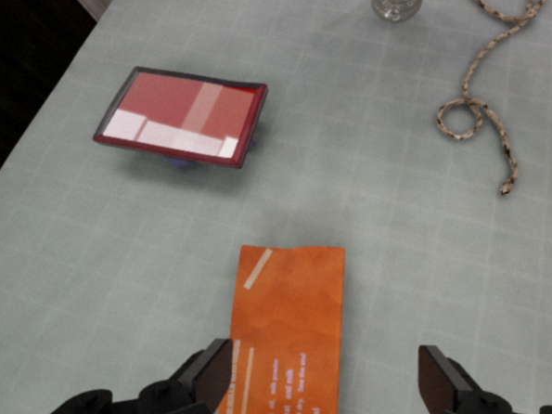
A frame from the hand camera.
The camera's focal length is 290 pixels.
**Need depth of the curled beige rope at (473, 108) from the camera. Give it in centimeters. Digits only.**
27.6

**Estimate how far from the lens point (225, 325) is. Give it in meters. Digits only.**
0.273

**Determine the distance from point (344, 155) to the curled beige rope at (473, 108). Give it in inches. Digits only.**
5.8

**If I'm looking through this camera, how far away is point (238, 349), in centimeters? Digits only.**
21.8

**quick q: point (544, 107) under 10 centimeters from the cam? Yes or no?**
No.

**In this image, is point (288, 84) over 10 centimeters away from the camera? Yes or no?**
Yes.

